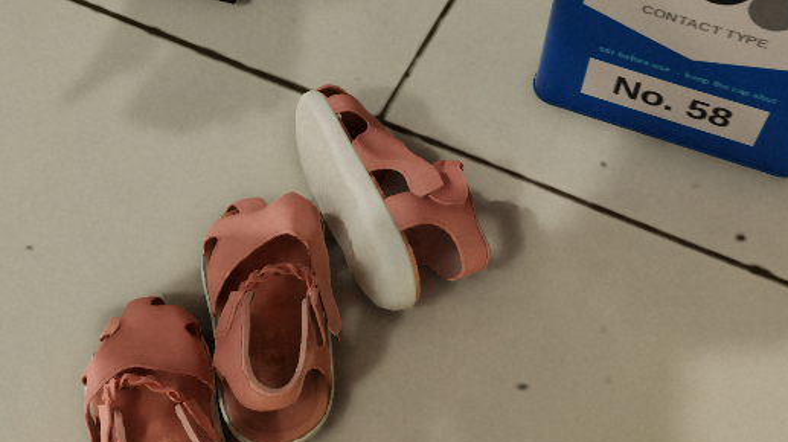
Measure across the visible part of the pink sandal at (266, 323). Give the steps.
True size ≈ 6.5 cm
Edges: (213, 329), (339, 315)
Size in pixels = √((339 − 213)² + (329 − 315)²) = 127 px
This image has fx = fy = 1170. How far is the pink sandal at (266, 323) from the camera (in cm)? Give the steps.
Distance = focal length × true size ÷ size in pixels = 1170 × 6.5 ÷ 127 = 59.9 cm
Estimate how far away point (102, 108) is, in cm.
72.7
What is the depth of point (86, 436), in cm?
60.7
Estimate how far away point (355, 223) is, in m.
0.631
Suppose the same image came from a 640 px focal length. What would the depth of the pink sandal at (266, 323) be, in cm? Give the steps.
Distance = focal length × true size ÷ size in pixels = 640 × 6.5 ÷ 127 = 32.8 cm
